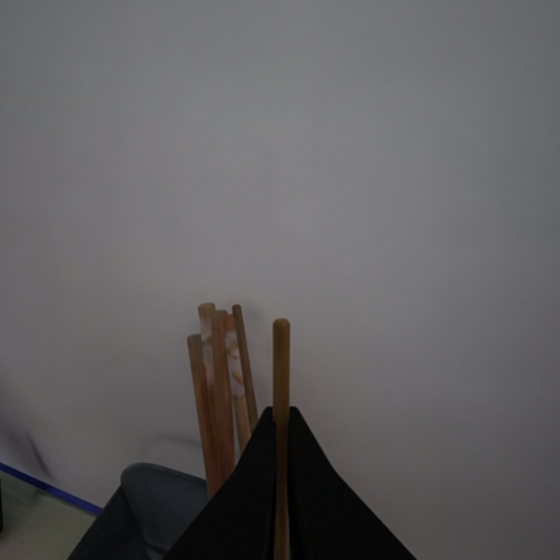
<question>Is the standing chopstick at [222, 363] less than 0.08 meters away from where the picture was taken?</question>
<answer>no</answer>
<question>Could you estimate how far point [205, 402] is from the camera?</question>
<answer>0.165 meters</answer>
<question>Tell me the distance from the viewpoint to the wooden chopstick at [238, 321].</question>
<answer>0.151 meters</answer>
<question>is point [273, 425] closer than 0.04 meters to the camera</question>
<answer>no</answer>
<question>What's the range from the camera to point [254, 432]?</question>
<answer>0.084 meters</answer>
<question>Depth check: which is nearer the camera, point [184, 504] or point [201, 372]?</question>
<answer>point [201, 372]</answer>
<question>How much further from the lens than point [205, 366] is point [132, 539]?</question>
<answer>0.083 meters</answer>
